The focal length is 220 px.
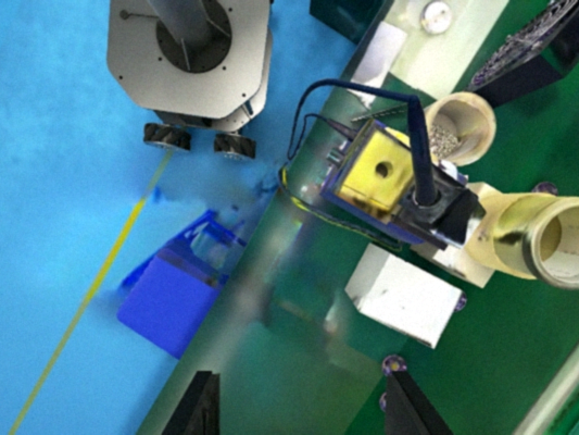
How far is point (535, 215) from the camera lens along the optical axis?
227mm

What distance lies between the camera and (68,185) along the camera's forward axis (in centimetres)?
108.8

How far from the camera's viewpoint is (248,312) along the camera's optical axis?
15.30 inches

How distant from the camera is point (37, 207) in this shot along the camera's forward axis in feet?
3.594

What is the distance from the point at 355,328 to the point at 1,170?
1739 mm

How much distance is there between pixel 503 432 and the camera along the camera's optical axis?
41.5 cm

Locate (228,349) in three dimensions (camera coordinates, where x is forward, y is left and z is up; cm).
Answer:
(39.4, 10.9, -23.6)

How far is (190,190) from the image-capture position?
3.601 ft

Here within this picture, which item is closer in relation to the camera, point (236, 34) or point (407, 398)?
point (407, 398)

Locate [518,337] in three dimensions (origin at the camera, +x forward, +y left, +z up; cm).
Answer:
(39.9, -41.3, -21.6)

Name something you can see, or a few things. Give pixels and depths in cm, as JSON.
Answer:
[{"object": "black fan", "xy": [564, 29], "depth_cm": 23.4}, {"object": "pale work mat", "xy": [415, 59], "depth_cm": 35.4}, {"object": "white paper sheet", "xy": [380, 44], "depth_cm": 34.8}, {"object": "white box", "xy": [427, 302], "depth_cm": 30.9}, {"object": "blue plastic stool", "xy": [171, 326], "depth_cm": 68.2}, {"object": "cream tape roll", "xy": [530, 252], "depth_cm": 22.3}]

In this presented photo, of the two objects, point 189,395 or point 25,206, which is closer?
point 189,395

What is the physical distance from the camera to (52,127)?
3.487 ft

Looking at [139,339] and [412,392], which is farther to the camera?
[139,339]

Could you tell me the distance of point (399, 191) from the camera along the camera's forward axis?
0.873 feet

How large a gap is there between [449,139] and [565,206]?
187 mm

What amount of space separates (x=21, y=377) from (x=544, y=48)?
221.1 cm

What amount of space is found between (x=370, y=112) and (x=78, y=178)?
4.541ft
